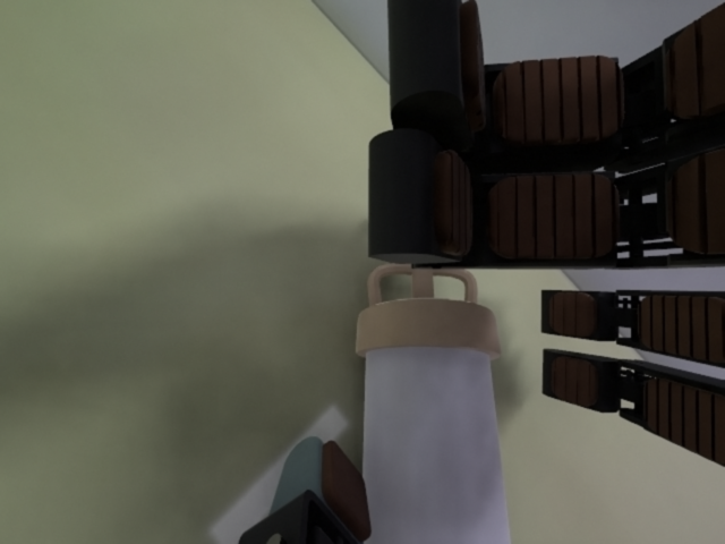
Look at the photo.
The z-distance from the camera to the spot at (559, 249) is 0.06 m.
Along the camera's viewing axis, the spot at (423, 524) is 0.08 m out.
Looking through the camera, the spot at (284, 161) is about 0.16 m away.
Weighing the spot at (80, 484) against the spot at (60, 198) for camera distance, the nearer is the spot at (80, 484).
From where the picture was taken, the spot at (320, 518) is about 0.06 m away.
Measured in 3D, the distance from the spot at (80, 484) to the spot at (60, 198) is 0.10 m.
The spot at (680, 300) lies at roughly 0.09 m from the camera.
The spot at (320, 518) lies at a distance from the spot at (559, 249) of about 0.08 m.
